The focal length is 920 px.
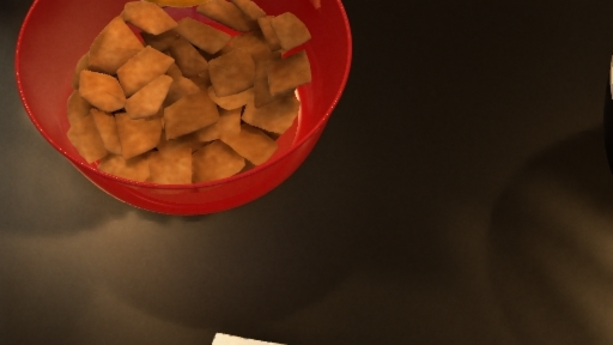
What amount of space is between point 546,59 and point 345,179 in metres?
0.10

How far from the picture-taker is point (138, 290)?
1.090 feet

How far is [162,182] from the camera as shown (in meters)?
0.34

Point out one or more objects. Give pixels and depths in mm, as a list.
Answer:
- orange-brown chunk [161,20]: 367 mm

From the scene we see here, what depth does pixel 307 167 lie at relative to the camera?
360mm

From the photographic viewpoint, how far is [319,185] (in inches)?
13.99

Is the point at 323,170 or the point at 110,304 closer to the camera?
the point at 110,304

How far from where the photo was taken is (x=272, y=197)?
0.35 metres

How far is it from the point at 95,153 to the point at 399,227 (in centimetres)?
11.7

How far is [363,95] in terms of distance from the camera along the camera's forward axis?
377 millimetres

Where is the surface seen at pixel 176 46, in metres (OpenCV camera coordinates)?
(-0.052, -0.050, 0.367)

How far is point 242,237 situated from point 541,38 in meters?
0.16

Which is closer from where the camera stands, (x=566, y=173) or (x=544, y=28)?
(x=566, y=173)

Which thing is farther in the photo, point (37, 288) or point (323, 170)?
point (323, 170)

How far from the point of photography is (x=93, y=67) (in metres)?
0.36

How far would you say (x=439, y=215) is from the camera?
0.35m

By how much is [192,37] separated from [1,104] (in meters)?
0.08

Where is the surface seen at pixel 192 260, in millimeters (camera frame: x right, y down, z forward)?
(-42, 32, 339)
